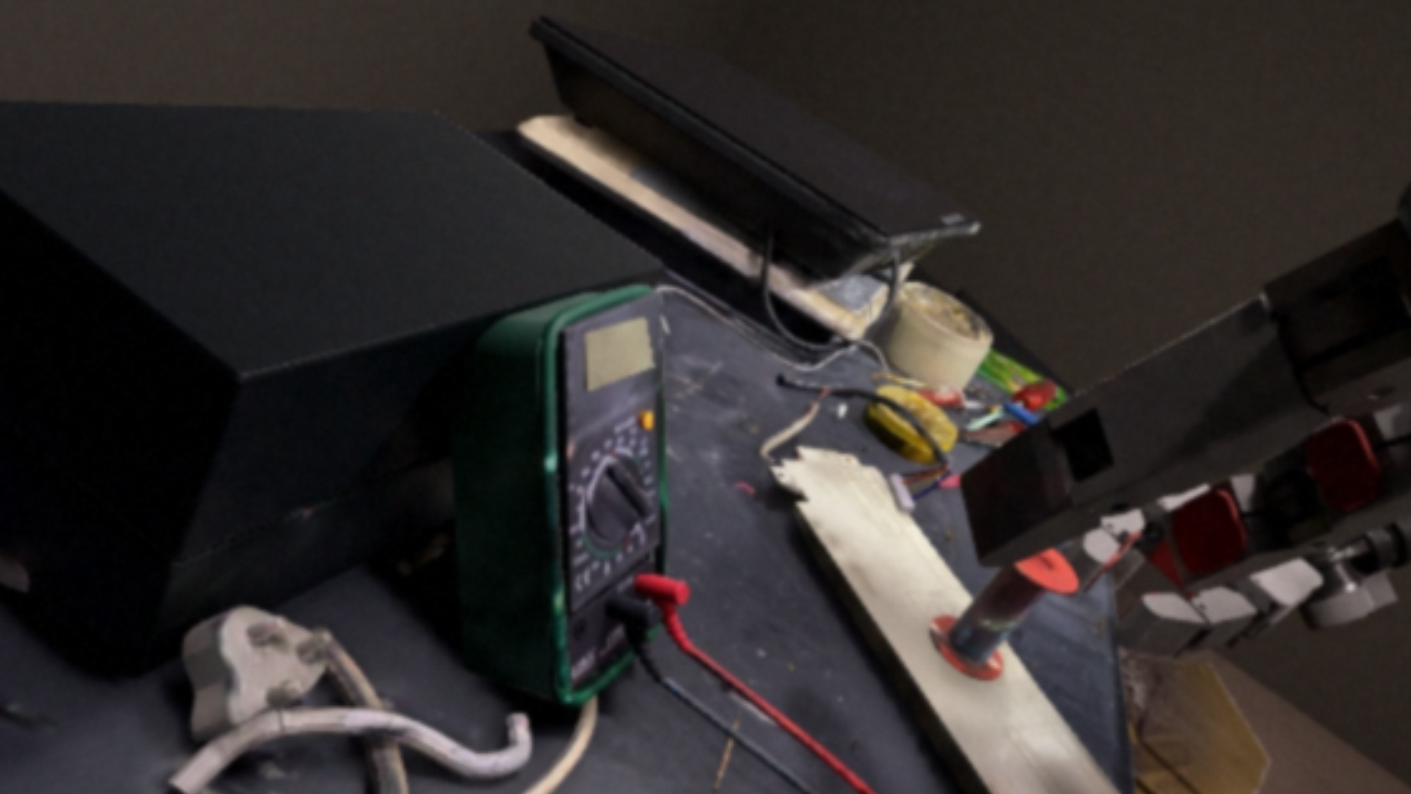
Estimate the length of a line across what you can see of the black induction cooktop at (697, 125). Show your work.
Real size ~ 36.4 cm
Edge pixels: (531, 24), (916, 259)
Size in the image = sqrt((916 - 531)**2 + (259 - 24)**2) = 451 px
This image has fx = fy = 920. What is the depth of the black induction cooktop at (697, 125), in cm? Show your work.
Depth = focal length * real size / size in the image = 920 * 36.4 / 451 = 74.3 cm
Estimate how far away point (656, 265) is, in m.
0.405
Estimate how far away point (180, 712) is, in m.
0.294
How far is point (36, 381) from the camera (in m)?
0.261
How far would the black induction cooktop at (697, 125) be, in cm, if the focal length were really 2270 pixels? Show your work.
Depth = focal length * real size / size in the image = 2270 * 36.4 / 451 = 183.2 cm
